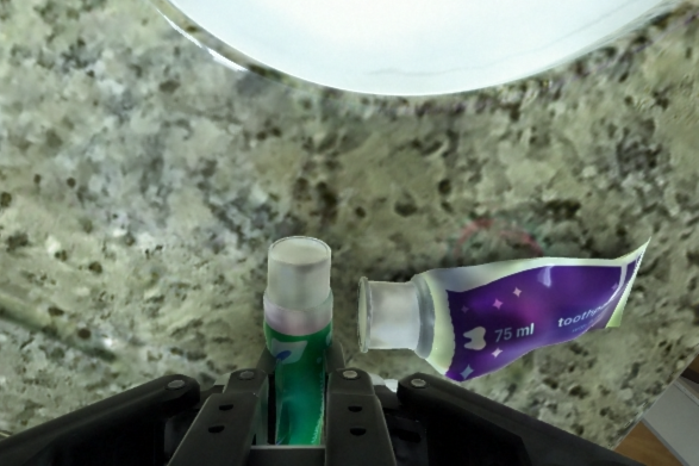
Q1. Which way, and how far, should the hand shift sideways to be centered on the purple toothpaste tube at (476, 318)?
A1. Approximately 0.072 m right.

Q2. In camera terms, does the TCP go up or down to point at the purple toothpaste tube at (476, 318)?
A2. Move up in the image.

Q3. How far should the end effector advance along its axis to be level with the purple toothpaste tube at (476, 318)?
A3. I'd say 0.007 m.

